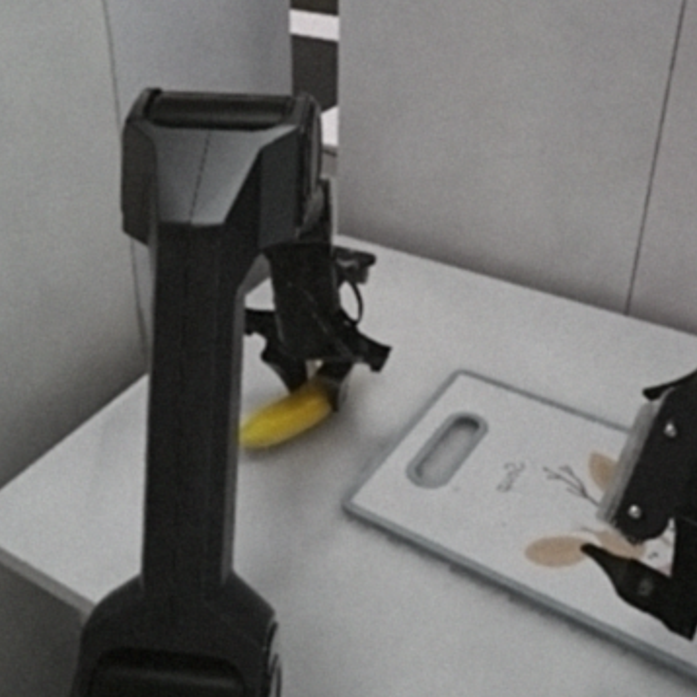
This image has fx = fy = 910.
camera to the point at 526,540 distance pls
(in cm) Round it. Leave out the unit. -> 75
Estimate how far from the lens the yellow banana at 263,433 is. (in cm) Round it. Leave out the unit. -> 82
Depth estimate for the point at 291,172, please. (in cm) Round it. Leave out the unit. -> 44
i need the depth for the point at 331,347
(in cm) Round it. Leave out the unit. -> 82
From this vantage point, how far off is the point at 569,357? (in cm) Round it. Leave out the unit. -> 96
